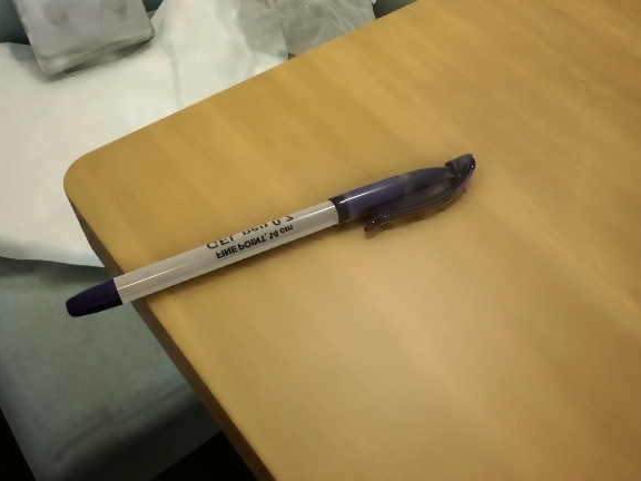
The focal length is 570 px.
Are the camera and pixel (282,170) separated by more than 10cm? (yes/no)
Yes.

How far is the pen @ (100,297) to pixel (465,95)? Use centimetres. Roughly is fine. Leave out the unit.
16

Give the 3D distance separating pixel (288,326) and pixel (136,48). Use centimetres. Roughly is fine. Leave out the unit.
57

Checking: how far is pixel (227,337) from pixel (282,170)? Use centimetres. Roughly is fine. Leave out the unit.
7

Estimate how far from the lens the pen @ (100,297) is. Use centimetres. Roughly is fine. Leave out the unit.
17

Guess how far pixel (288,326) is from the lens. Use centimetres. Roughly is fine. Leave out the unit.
17

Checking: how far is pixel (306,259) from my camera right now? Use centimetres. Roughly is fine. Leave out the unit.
19

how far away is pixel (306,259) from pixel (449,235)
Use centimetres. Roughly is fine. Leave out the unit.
5

